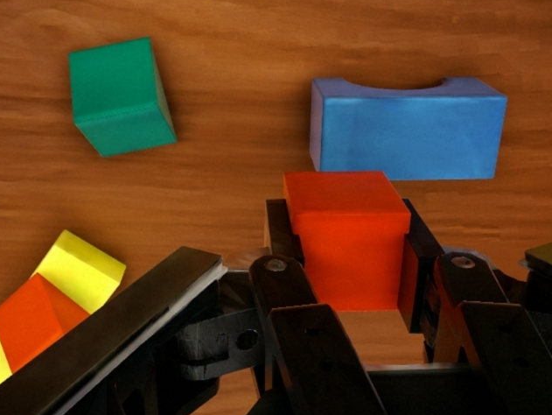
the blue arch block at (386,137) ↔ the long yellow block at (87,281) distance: 4.9 inches
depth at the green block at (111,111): 7.7 inches
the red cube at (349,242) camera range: 5.9 inches
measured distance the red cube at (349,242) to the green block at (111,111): 3.8 inches
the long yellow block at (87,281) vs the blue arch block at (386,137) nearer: the blue arch block
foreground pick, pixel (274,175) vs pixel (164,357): pixel (164,357)
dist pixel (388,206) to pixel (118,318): 3.0 inches
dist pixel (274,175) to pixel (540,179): 4.2 inches
